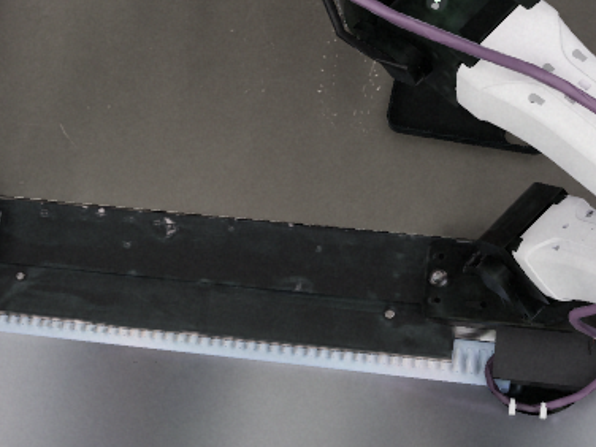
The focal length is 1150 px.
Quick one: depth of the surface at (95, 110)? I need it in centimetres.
113.6 cm

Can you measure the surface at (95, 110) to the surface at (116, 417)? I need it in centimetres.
30.5 cm

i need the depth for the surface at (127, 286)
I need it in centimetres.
107.8 cm

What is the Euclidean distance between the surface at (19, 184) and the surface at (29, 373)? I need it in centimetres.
18.8 cm

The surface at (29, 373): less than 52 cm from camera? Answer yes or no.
no

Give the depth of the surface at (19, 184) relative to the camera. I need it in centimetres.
112.4 cm

